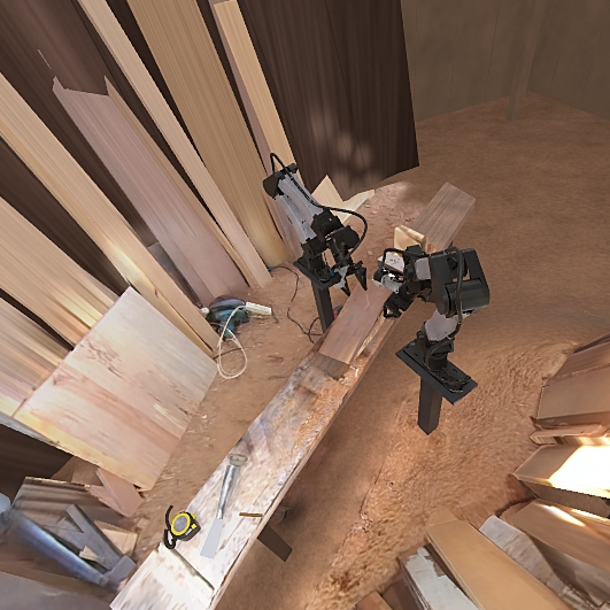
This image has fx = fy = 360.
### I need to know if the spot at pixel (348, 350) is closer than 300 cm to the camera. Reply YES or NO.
YES.

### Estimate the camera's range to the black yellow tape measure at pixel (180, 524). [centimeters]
84.2

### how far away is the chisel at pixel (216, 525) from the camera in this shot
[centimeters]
84.8

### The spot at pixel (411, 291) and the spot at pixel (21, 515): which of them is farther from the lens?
spot at pixel (21, 515)

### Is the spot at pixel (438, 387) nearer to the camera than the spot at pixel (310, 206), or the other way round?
spot at pixel (438, 387)

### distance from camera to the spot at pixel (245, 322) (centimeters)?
216.4

